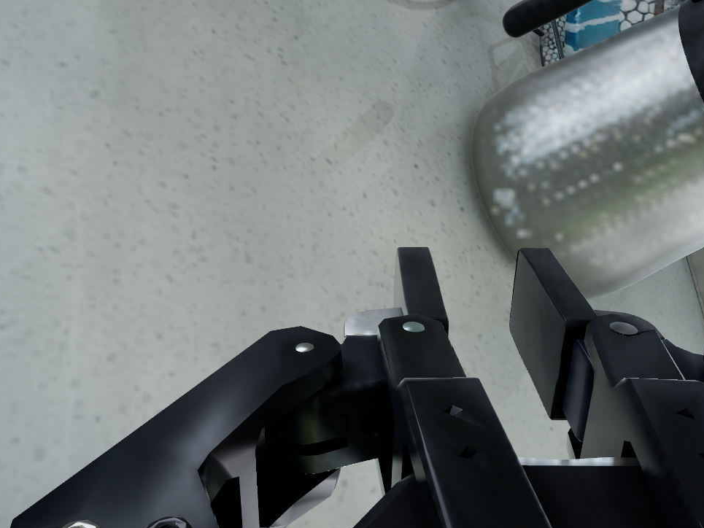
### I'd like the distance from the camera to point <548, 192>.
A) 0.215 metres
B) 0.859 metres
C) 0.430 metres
C

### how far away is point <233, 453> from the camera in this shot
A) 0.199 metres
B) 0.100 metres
B

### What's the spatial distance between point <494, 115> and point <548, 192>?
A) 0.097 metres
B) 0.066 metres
B

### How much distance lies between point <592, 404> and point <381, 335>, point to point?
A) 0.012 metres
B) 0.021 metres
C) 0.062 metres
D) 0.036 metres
D

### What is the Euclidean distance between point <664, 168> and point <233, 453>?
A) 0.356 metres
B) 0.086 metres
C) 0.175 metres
A

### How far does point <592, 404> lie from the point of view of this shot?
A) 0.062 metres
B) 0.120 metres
B

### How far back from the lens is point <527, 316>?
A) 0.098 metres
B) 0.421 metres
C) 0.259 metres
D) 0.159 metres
D

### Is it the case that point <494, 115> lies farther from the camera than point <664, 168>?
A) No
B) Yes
B

